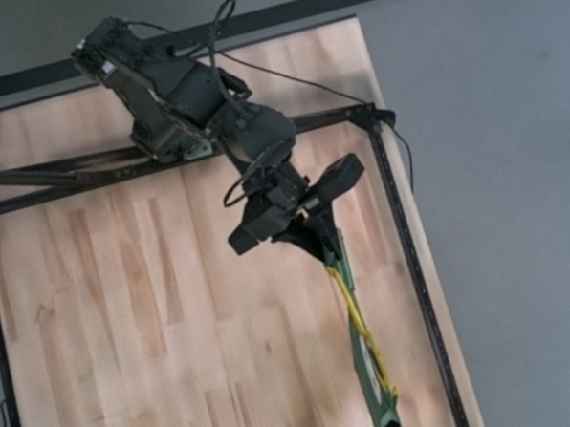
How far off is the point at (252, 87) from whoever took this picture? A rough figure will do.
I'd estimate 148cm.

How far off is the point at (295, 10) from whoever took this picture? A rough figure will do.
I'd estimate 245cm.

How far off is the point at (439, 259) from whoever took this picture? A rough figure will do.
I'd estimate 228cm.

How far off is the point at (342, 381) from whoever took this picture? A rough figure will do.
I'd estimate 136cm.

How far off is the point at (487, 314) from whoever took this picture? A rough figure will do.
I'd estimate 224cm.

